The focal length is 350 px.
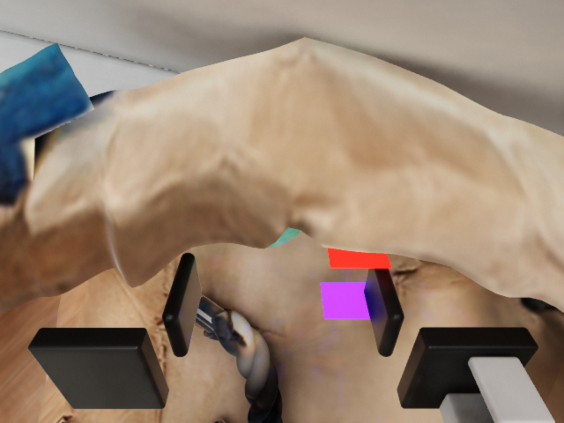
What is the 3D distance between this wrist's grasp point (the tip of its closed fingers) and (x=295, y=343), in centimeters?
7.7

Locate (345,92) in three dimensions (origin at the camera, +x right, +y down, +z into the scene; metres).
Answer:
(0.012, -0.023, 0.069)

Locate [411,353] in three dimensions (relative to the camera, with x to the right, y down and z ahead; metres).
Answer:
(0.033, 0.036, 0.090)

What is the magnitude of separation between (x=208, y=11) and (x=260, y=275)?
4.94 inches

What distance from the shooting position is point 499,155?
62 millimetres

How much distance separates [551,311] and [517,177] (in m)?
0.142

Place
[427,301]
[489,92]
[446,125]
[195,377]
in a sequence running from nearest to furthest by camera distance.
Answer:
[446,125]
[489,92]
[427,301]
[195,377]

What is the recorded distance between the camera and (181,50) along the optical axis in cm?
12.5

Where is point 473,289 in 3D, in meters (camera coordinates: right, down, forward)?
(0.089, 0.036, 0.165)

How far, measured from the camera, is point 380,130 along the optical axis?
63 mm

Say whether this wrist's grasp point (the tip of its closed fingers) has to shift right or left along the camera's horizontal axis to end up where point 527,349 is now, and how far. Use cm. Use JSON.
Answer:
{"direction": "right", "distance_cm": 5.6}

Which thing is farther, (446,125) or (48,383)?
(48,383)

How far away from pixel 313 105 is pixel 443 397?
83 millimetres

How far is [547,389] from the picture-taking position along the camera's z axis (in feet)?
0.546

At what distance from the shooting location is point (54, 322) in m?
0.167

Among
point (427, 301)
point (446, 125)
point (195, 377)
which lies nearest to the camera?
point (446, 125)

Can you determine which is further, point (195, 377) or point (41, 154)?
point (195, 377)

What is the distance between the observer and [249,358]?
16.6 centimetres

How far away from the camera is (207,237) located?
0.201 feet

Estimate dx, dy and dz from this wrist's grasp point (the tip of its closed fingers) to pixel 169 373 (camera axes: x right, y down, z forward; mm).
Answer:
(-61, 67, 72)

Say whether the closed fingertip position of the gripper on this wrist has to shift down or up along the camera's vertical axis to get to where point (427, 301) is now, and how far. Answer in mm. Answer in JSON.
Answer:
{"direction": "down", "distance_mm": 23}

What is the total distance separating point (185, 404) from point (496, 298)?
0.169 metres

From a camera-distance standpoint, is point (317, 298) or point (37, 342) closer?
point (37, 342)

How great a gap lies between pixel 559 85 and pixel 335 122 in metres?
0.047

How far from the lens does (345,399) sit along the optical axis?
0.592 ft

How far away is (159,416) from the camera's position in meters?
0.196

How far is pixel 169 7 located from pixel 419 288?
15.1 centimetres
